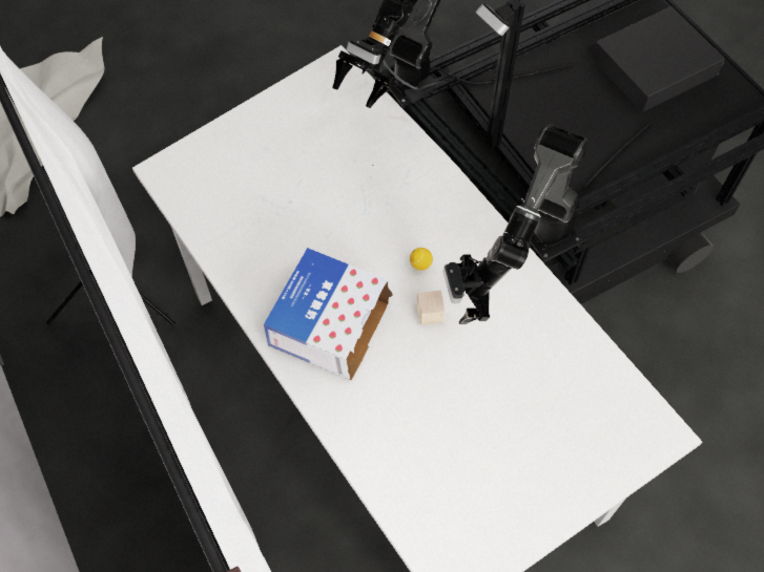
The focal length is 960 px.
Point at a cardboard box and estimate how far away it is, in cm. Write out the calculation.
Location: (318, 299)
Edges: (305, 361), (347, 264)
Size in pixels = sqrt((347 - 305)**2 + (361 - 264)**2) = 106 px
Physical size ~ 25.2 cm
Distance from the camera = focal length * physical size / size in pixels = 960 * 25.2 / 106 = 228.2 cm
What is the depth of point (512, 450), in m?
2.151
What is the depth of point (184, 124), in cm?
364.4
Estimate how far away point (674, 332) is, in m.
3.069
